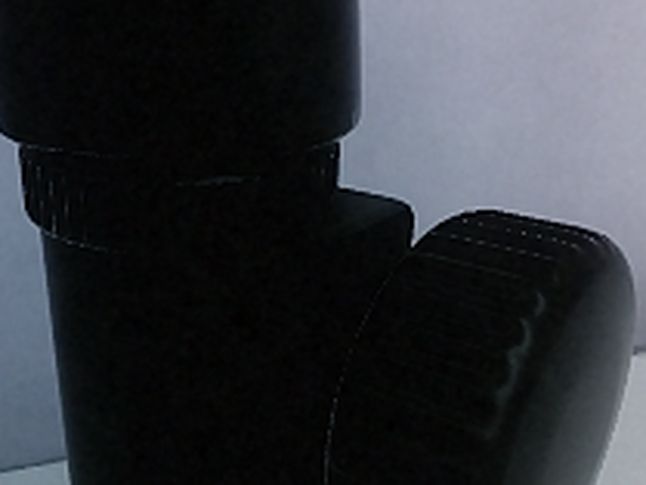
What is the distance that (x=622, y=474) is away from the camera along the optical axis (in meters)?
0.308

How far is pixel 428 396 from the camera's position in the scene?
40 mm

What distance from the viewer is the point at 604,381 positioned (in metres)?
0.047

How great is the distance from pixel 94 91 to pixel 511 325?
0.079 ft

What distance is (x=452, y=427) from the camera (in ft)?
0.128

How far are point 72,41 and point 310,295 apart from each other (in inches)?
0.71

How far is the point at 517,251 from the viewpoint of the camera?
0.142ft

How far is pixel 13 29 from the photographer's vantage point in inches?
1.86

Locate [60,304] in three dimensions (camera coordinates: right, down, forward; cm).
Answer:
(-1.7, 0.4, 5.4)

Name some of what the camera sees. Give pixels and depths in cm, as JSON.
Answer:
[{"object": "black microphone tripod stand", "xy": [205, 458], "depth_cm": 5.4}]

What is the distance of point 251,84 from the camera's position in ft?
0.152

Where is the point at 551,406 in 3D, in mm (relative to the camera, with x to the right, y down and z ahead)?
(10, 8, 41)

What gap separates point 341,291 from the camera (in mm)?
50

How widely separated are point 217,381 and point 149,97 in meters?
0.017
